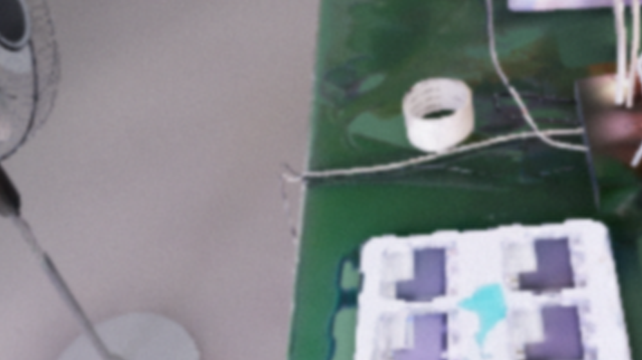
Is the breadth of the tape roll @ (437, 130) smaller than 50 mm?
No.
